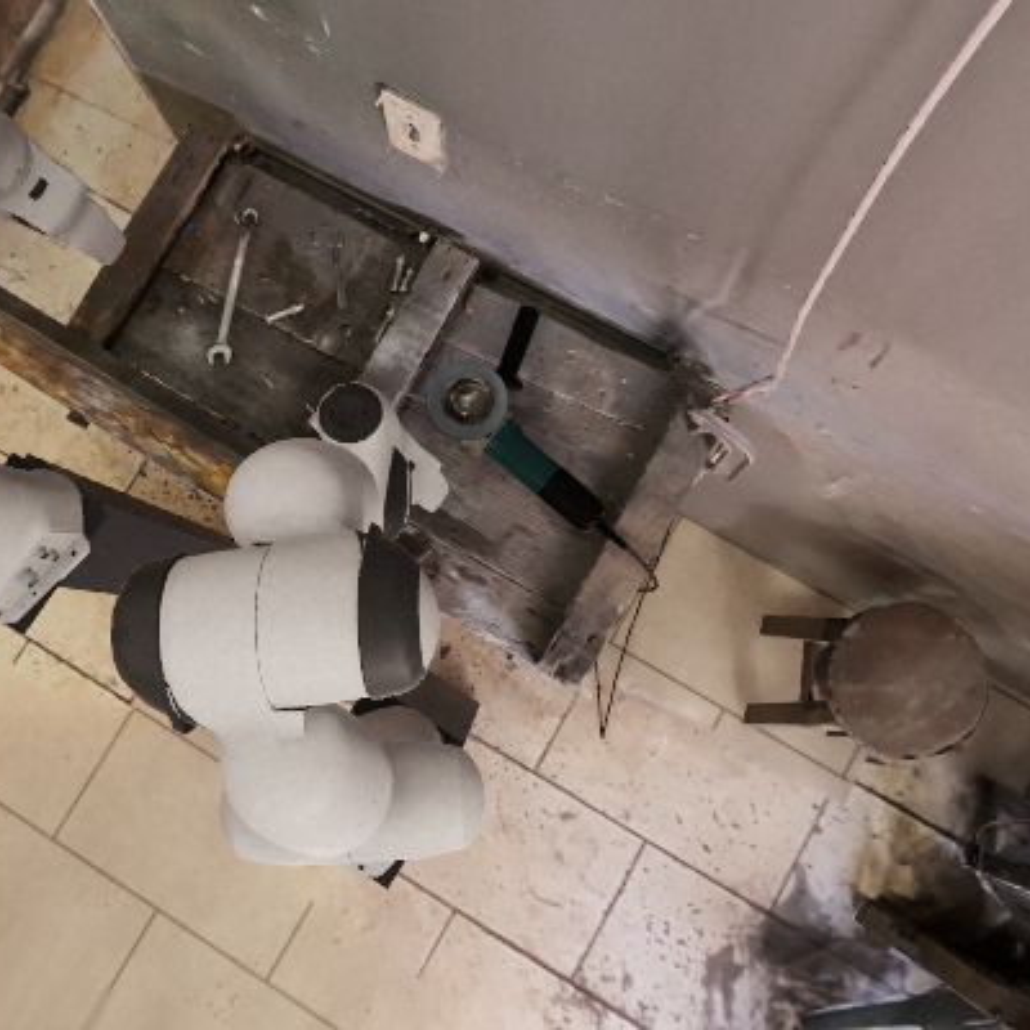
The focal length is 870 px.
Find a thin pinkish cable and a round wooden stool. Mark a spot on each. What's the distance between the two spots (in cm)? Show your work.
Thin pinkish cable: pixel (760, 387), depth: about 100.3 cm
Round wooden stool: pixel (930, 678), depth: about 146.7 cm
Offset in the image plane: about 61.4 cm
Depth offset = 146.7 - 100.3 = 46.4 cm
Distance = sqrt(offset in the image plane^2 + depth offset^2) = sqrt(61.4^2 + 46.4^2) = 77.0 cm
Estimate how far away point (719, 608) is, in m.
2.037
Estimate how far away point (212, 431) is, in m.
1.220
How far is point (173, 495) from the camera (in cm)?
214.5
